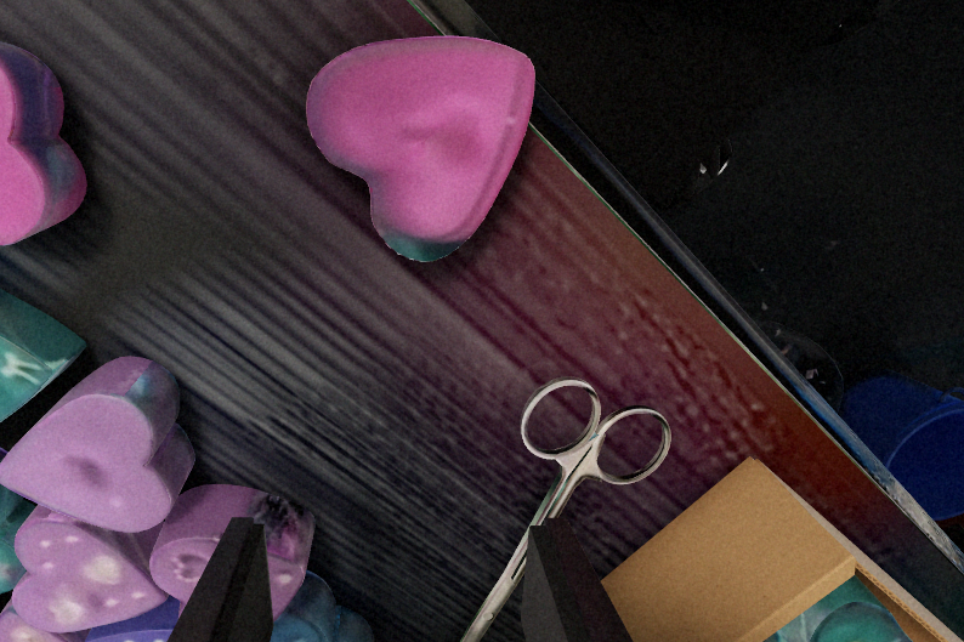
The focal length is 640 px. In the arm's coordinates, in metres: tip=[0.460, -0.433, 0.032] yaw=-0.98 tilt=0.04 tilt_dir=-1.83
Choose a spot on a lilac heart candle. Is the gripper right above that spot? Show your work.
Lilac heart candle: at (128, 418)
Spot straight below the gripper: (391, 420)
Error right in the image: about -0.063 m
Error up in the image: about 0.013 m
Image right, in the arm's axes = (cos(yaw), sin(yaw)) = (cos(-0.98), sin(-0.98)) = (0.557, -0.830)
Image up, in the arm's axes = (-sin(yaw), cos(yaw)) = (0.830, 0.557)
Move = error right * image right + error up * image up = -0.063 * (0.557, -0.830) + 0.013 * (0.830, 0.557) = (-0.024, 0.060) m
Goal = tip + move = (0.460, -0.433) + (-0.024, 0.060) = (0.436, -0.373) m
Distance to move = sqrt((-0.024)^2 + 0.060^2) = 0.065 m
Lined up (within 0.02 m)? 0.065 >= 0.02, so no
